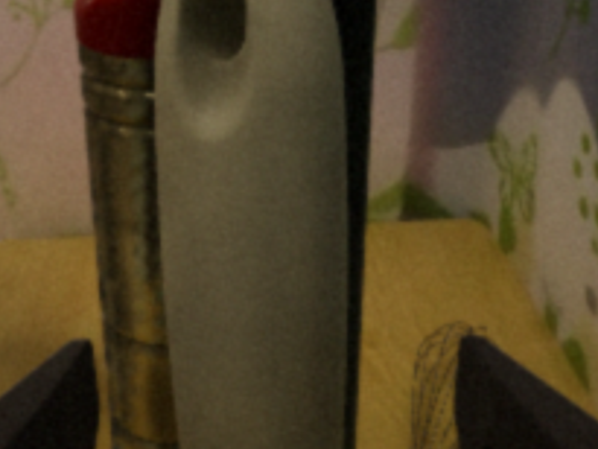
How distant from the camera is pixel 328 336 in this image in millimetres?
104

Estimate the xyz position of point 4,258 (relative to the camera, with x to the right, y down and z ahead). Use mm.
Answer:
(-284, 31, 744)

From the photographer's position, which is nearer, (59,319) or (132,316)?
(132,316)

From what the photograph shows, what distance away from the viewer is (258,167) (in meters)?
0.09

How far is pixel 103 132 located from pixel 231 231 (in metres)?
0.03

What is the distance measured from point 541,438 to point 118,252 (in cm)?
6.8

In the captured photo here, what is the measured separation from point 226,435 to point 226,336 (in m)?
0.01

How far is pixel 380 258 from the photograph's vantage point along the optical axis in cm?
74.3

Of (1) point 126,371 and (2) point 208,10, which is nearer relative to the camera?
(2) point 208,10

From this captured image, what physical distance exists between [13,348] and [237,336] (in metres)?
0.58

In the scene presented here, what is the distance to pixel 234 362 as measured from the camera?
10.2 cm

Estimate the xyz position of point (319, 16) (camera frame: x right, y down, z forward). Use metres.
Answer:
(0.002, -0.025, 0.089)

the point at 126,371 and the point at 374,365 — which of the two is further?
the point at 374,365

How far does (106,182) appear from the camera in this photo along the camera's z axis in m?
0.12

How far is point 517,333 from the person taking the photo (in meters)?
0.65

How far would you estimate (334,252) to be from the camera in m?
0.10

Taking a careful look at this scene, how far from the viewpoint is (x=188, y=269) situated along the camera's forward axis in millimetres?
100

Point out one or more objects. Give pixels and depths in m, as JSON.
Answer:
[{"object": "whisk", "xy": [269, 161], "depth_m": 0.091}]
